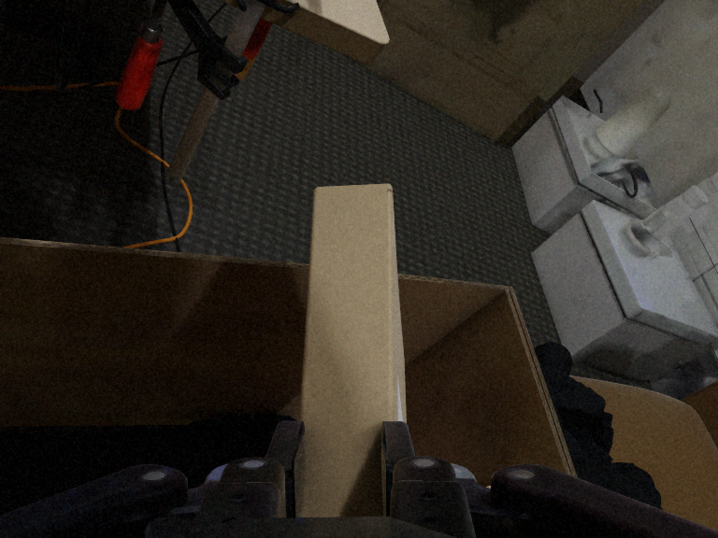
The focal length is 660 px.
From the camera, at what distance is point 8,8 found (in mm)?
1252

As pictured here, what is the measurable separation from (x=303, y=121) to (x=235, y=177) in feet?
1.184

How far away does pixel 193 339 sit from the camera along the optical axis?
38.2cm

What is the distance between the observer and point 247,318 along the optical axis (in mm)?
369

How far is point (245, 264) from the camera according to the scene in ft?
1.037

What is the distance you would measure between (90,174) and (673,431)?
1096 millimetres

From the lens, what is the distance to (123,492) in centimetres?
11.8

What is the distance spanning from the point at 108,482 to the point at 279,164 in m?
1.509

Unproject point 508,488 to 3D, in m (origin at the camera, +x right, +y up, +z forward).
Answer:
(0.027, -0.040, 0.121)

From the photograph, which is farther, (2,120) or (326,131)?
(326,131)

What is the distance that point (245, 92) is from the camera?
5.562 ft

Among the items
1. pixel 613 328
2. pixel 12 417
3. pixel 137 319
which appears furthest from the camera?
pixel 613 328

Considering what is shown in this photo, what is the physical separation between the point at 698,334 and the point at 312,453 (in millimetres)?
1830

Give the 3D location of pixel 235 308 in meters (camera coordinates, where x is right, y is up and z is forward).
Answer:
(-0.067, -0.021, 0.356)

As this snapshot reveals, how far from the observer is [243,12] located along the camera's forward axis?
20.01 inches

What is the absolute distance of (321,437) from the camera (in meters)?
0.175

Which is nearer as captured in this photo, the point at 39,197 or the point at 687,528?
the point at 687,528

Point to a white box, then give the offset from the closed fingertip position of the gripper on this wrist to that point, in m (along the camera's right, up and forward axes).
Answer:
[625, 294], offset (0.678, -0.014, 1.492)
